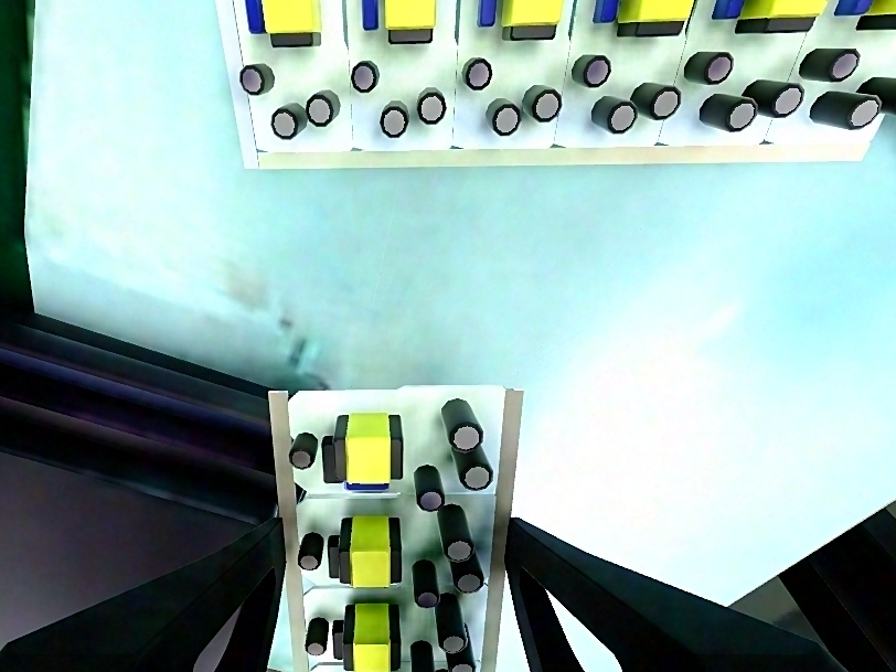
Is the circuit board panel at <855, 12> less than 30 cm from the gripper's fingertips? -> Yes
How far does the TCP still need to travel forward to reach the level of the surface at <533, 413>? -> 7.8 cm
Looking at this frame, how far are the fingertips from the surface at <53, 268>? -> 15.9 cm
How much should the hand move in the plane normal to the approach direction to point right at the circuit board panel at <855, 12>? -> Right by 11.2 cm, up by 13.0 cm
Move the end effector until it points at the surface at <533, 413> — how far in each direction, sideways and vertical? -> Right by 6.1 cm, up by 0.5 cm
